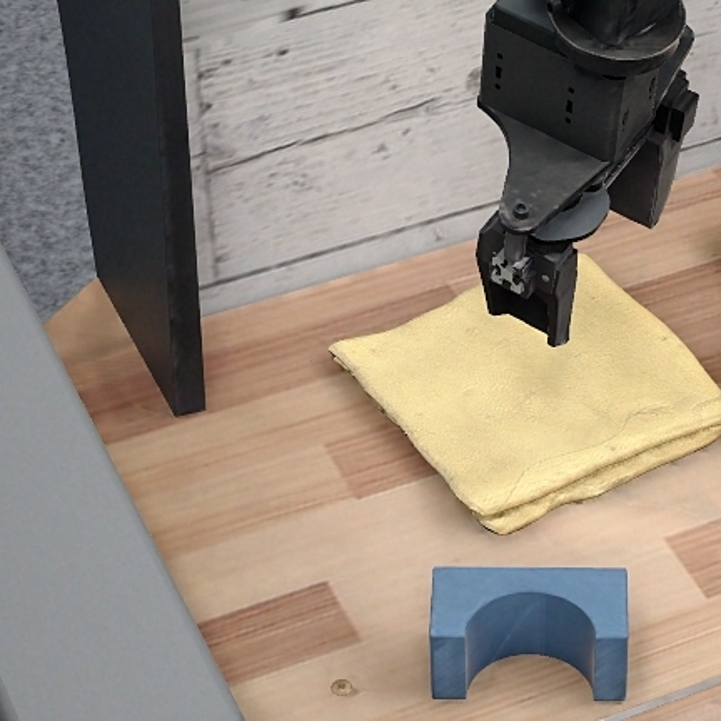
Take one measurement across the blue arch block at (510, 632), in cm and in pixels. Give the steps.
Physical size ≈ 6.1 cm
Edges: (429, 632), (629, 634)
Size in pixels = sqrt((629 - 429)^2 + (634 - 632)^2) = 200 px
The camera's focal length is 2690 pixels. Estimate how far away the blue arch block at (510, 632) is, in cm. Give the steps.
Distance = focal length * physical size / size in pixels = 2690 * 6.1 / 200 = 82.0 cm
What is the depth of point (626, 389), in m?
0.938
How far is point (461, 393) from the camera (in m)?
0.937
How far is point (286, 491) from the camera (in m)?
0.914
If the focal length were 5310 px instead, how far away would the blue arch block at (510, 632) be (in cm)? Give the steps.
Distance = focal length * physical size / size in pixels = 5310 * 6.1 / 200 = 162.0 cm
